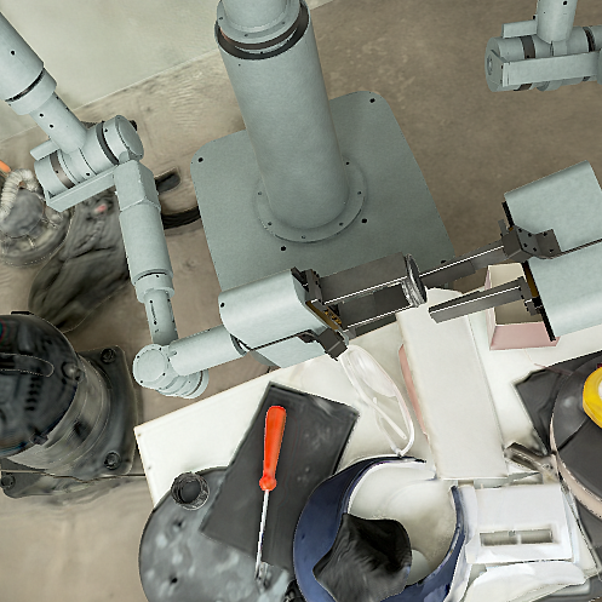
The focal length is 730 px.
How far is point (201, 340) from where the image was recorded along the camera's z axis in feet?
2.647

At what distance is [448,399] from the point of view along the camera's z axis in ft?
2.944

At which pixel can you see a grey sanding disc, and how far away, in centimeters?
(200, 580), 90.8 centimeters

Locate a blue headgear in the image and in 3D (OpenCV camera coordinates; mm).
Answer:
(310, 544), at (12, 298, 886)

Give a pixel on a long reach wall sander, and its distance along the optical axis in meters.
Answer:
(18, 224), 2.044 meters

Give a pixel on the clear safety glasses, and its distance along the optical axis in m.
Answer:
[363,366], 0.980 m

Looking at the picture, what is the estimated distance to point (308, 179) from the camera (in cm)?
145.7

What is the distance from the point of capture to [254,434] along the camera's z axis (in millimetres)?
981

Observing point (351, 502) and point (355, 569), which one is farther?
point (351, 502)

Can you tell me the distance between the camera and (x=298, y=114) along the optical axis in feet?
4.253

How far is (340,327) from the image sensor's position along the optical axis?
82.5 cm

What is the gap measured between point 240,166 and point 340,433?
924 mm

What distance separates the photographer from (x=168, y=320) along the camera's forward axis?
89.3 centimetres

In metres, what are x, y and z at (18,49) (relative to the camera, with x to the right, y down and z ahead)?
(-0.340, -0.303, 0.887)

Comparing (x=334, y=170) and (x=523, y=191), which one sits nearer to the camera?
(x=523, y=191)

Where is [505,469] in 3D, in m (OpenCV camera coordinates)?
(0.253, 0.208, 0.892)

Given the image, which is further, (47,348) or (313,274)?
(47,348)

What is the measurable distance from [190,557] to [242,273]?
776 millimetres

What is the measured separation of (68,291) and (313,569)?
135.0 cm

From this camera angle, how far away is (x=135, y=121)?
226.4 cm

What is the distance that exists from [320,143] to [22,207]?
1.027 metres
